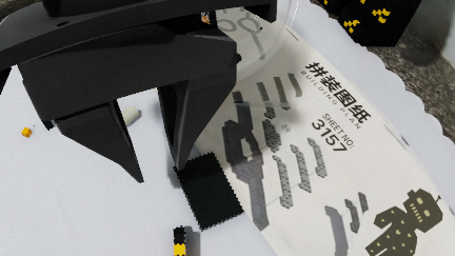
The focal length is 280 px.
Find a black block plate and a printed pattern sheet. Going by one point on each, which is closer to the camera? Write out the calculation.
Black block plate: at (199, 177), depth ≈ 19.9 cm
Printed pattern sheet: at (302, 133), depth ≈ 22.2 cm
Compare the depths: 19.9 < 22.2
Closer to the camera: black block plate
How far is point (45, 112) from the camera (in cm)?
8.0
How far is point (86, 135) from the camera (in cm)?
9.5
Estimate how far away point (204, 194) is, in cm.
19.3
